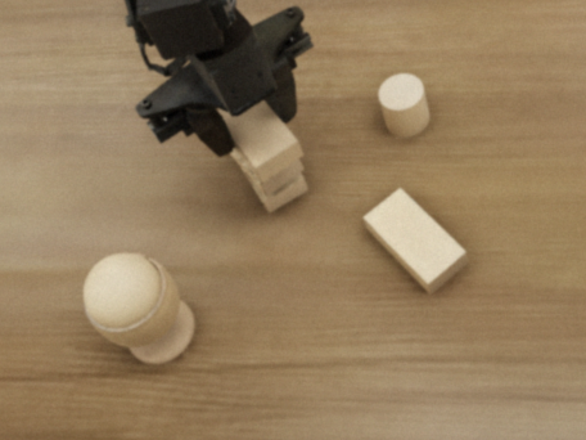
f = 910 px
Q1. Out of the spot at pixel <112, 170> and the wooden block at pixel <424, 264>, which is closer in? Answer in a sentence.
A1. Looking at the spot at pixel <112, 170> and the wooden block at pixel <424, 264>, what sits nearer the lens is the wooden block at pixel <424, 264>.

Q2. Work out how far the light wooden egg cup at pixel <170, 340> is from the camera's viewpoint. Answer in a sentence.
A2. The light wooden egg cup at pixel <170, 340> sits 54.4 cm from the camera.

Q3. is the spot at pixel <22, 291> closer than 110 cm to the camera
A3. yes

Q4. In this picture, how far from the camera is the light wooden cylinder at pixel <406, 110>? Answer in a sentence.
A4. From the lens, the light wooden cylinder at pixel <406, 110> is about 55.6 cm away.

Q5. How far back from the lens is the spot at pixel <445, 21>? Answer in a sentence.
A5. The z-distance from the camera to the spot at pixel <445, 21> is 62.0 cm.

Q6. Estimate the distance from the camera to the spot at pixel <107, 62>. Answer in a sentence.
A6. Judging by eye, the spot at pixel <107, 62> is 67.5 cm from the camera.

Q7. depth from camera for the spot at pixel <88, 247>
Answer in a sentence.
A7. The camera is separated from the spot at pixel <88, 247> by 60.0 cm.

Q8. how far away is the spot at pixel <542, 233> from the camera in this shot
Answer in a sentence.
A8. The spot at pixel <542, 233> lies at roughly 52.7 cm from the camera.

